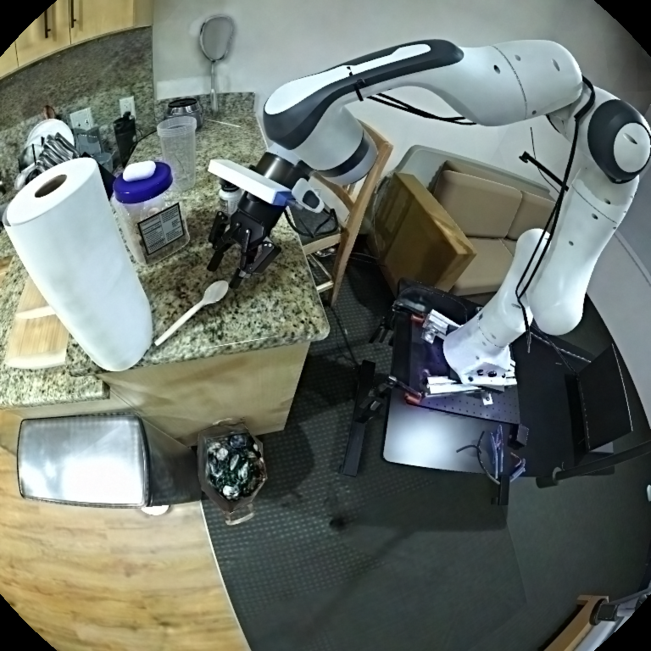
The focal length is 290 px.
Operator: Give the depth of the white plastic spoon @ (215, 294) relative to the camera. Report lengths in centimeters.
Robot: roughly 50.0 cm
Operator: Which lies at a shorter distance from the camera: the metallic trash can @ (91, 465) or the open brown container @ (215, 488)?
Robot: the metallic trash can
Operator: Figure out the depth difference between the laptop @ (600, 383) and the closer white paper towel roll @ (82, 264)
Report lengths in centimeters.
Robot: roughly 47.7 cm
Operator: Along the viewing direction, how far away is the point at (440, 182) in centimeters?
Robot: roughly 138.4 cm
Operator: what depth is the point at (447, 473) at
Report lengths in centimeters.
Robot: roughly 132.9 cm
